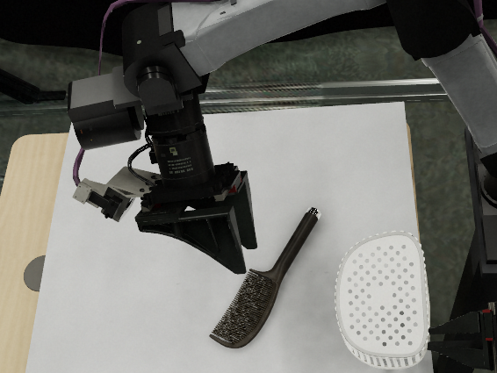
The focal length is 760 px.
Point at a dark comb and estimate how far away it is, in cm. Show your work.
Position in the image: (272, 277)
Endpoints: (226, 347), (311, 207)
Size in pixels = √((311 − 226)² + (347 − 207)²) = 164 px
Physical size ≈ 21.6 cm
Depth = focal length × physical size / size in pixels = 760 × 21.6 / 164 = 100.1 cm
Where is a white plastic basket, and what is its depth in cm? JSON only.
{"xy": [420, 278], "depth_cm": 72.3}
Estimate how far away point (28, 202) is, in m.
1.116
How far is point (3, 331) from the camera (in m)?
1.014
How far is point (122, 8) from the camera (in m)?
1.847
